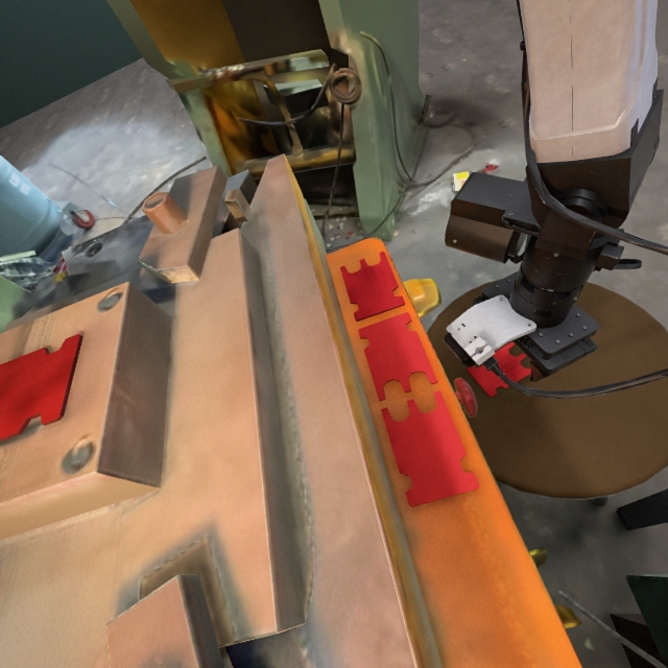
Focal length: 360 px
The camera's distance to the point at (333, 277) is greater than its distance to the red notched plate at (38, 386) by 8.2 inches.
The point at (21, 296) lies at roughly 15.9 inches from the camera.
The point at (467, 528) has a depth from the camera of 9.4 inches.
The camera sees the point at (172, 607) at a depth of 5.3 inches.
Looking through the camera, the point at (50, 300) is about 14.0 inches away.
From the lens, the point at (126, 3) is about 42.5 inches away.
